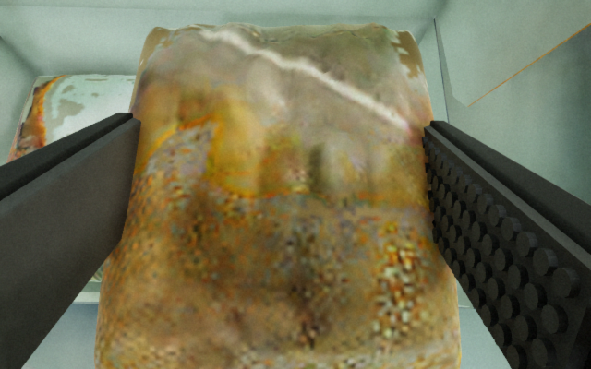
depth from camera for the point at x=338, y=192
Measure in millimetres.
82 mm
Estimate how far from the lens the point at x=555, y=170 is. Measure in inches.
7.4 in
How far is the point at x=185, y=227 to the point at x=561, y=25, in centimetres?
8.3 cm
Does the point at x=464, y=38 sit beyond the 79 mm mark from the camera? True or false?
true
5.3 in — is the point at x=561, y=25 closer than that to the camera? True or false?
true
